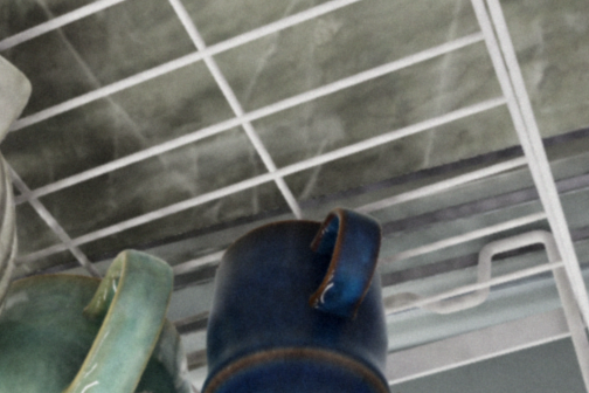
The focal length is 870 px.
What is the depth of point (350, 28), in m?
0.322
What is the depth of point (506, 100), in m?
0.284
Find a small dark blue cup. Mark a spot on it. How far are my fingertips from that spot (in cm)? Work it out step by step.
Where the fingertips would meet: pixel (271, 377), depth ~ 13.6 cm
Small dark blue cup: pixel (303, 322), depth ~ 28.1 cm
Forward = object depth - fingertip depth = 28.1 - 13.6 = 14.5 cm
Right of the fingertips ~ 0.2 cm
Down from the fingertips ~ 0.5 cm
Straight-line distance = sqrt(forward**2 + right**2 + down**2) = sqrt(14.5**2 + 0.2**2 + 0.5**2) = 14.5 cm
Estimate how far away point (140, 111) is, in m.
0.343
